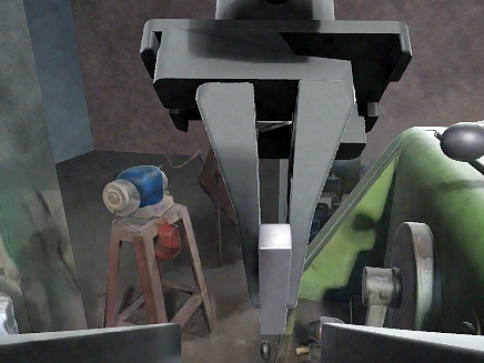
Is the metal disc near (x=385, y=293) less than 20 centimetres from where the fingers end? no
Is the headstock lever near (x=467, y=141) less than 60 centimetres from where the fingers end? yes
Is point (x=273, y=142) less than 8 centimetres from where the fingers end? no
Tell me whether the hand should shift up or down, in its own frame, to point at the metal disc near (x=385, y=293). down
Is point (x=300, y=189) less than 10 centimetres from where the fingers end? yes
